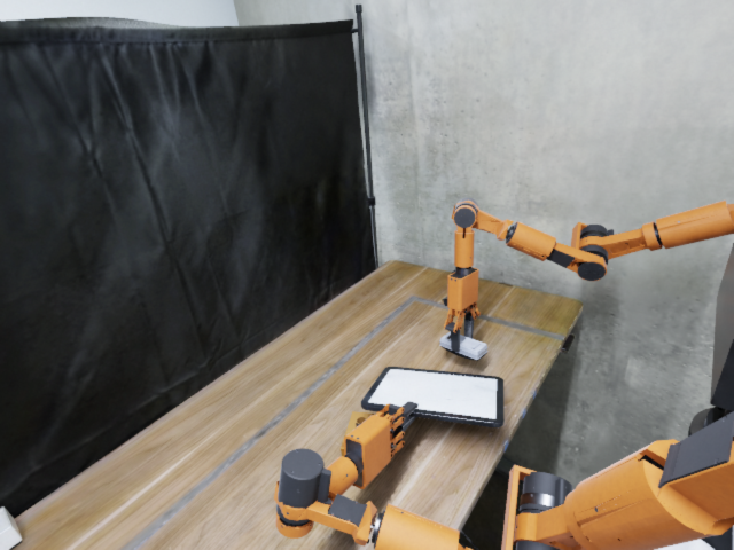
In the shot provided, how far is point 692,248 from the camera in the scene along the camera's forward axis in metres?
1.038

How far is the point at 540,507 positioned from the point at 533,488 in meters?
0.024

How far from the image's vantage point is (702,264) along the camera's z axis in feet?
3.405

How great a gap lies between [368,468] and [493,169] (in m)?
0.974

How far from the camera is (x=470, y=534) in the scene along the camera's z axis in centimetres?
152.4

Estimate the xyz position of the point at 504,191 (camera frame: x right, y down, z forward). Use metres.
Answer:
(0.430, -0.261, 1.284)

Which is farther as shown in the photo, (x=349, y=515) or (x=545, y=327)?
(x=545, y=327)

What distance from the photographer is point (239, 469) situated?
0.864 meters

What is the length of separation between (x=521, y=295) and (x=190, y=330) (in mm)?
1003

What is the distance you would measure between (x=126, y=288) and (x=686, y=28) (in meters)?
1.351

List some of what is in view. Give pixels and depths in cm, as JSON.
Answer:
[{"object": "grey whiteboard eraser", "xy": [466, 345], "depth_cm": 101.1}, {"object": "small whiteboard", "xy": [483, 400], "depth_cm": 83.6}]

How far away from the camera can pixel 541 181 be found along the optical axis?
1.199 m

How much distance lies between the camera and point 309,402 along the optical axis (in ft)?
3.328

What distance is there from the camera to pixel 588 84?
103.1cm

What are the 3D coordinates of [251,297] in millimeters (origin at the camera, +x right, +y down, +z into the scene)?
(-336, 65, 1191)

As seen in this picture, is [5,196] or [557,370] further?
[557,370]

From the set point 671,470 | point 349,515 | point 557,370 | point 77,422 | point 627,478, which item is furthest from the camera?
point 557,370

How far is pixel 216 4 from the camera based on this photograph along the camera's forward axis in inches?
63.16
